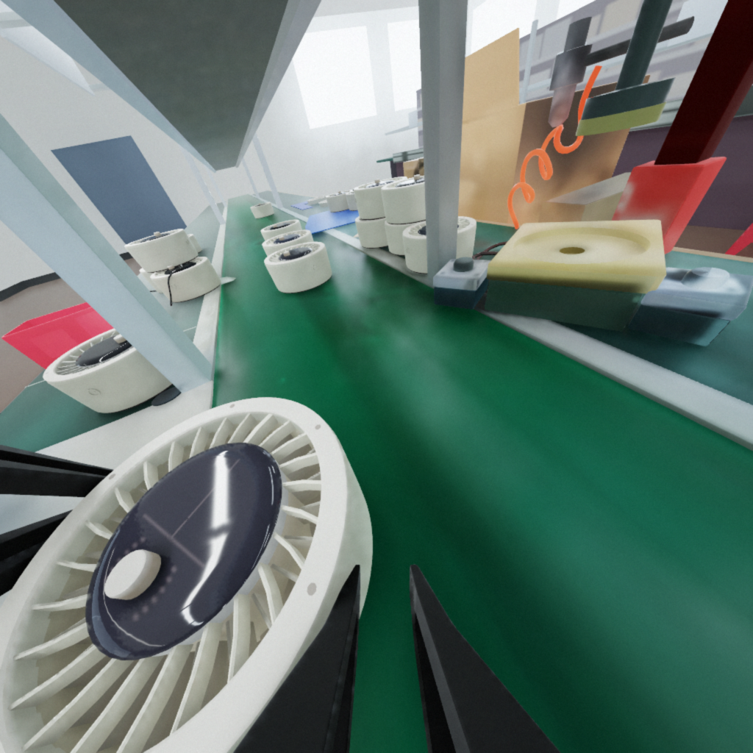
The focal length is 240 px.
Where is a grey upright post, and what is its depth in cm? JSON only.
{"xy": [125, 302], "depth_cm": 26.2}
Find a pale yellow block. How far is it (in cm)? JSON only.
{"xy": [540, 276], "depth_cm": 29.8}
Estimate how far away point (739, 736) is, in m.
0.10
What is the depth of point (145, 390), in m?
0.34
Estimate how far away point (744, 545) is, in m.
0.14
